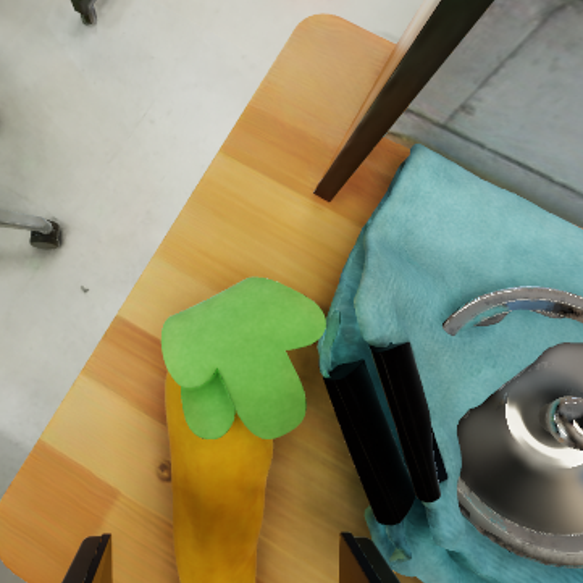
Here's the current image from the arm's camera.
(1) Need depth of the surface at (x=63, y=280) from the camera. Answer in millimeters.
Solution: About 589 mm.
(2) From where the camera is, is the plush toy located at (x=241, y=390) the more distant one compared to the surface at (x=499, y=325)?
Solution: No.
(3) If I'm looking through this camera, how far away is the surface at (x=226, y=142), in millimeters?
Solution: About 145 mm.
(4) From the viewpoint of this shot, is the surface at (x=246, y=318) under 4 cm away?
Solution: No.
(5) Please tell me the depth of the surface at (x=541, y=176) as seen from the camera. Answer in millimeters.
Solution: About 169 mm.
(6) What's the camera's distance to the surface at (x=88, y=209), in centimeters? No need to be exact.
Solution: About 64 cm.
